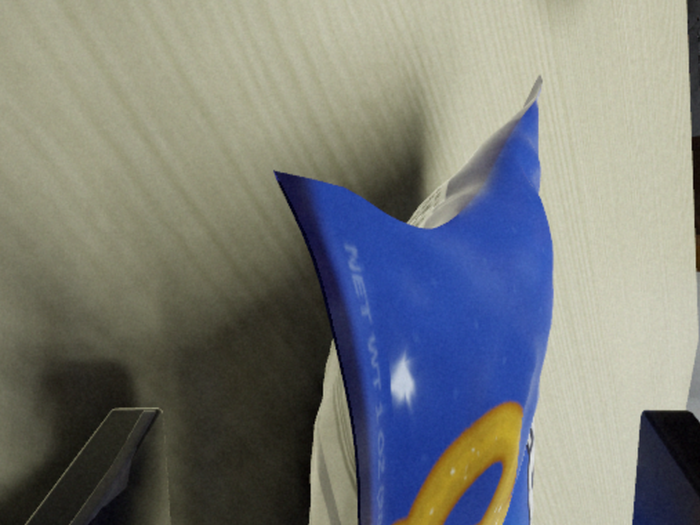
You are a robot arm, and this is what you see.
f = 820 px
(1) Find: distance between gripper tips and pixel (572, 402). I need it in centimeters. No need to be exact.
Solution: 27
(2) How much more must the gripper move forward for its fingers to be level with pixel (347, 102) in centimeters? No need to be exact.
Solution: 6
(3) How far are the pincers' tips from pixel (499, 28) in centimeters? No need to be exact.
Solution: 16
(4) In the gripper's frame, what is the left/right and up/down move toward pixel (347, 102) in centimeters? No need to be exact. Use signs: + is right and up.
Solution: -1, 5
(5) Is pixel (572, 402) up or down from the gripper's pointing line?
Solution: down
